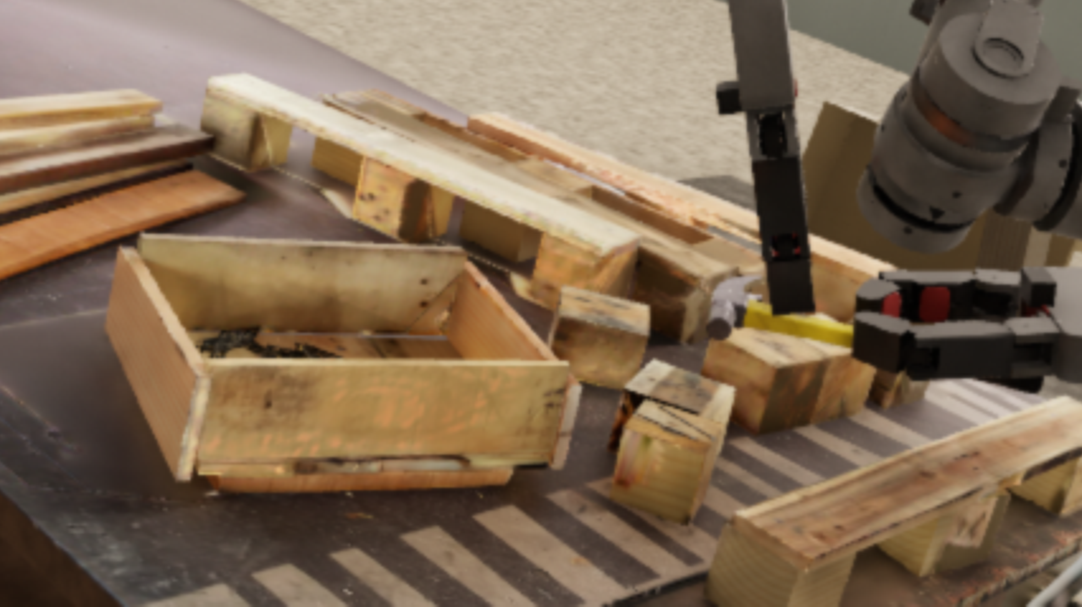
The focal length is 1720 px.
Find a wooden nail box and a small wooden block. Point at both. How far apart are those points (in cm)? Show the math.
Wooden nail box: pixel (163, 288), depth ≈ 158.0 cm
Small wooden block: pixel (674, 460), depth ≈ 152.0 cm
Difference in the image plane ≈ 48.7 cm
Depth difference = 158.0 − 152.0 = 6.0 cm
Straight-line distance = √(difference in the image plane² + depth difference²) = √(48.7² + 6.0²) = 49.1 cm
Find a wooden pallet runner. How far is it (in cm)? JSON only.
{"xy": [687, 206], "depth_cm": 216.0}
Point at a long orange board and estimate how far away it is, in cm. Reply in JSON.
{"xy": [85, 224], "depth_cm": 183.0}
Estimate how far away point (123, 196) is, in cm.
192.8
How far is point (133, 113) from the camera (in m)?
2.10
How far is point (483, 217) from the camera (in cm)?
208.6
